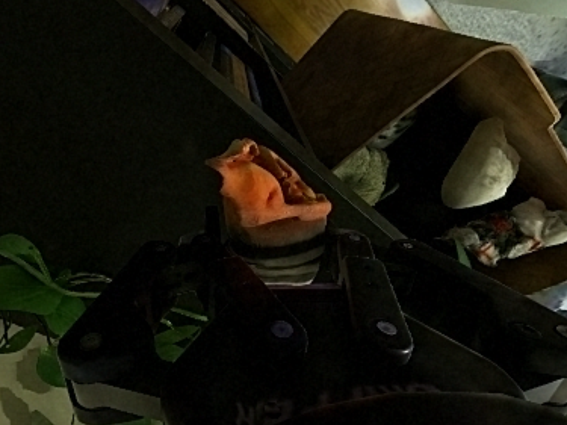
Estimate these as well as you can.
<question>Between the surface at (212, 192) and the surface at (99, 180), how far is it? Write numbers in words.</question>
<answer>Three inches.</answer>
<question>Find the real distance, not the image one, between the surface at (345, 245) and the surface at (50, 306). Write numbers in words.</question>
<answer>Nine inches.</answer>
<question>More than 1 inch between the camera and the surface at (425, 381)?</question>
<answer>Yes.</answer>
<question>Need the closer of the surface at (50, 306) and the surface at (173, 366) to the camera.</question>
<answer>The surface at (173, 366).</answer>
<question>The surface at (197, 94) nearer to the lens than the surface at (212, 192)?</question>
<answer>Yes.</answer>
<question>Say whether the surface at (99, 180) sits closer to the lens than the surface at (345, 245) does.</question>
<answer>No.</answer>
